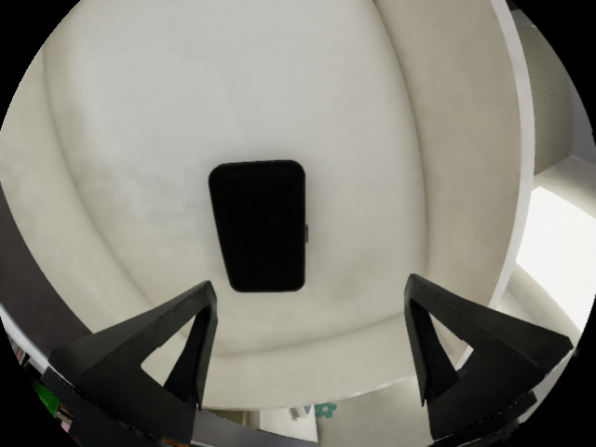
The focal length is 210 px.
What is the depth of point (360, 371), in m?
0.187
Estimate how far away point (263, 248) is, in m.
0.152
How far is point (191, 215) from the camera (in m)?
0.159
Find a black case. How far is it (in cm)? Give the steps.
Pixel: (241, 214)
Opposite edges: (216, 229), (308, 224)
Apparent size = sqrt((308 - 216)^2 + (229 - 224)^2) = 92 px
Real size: about 6.5 cm
Depth = focal length * real size / apparent size = 210 * 6.5 / 92 = 14.8 cm
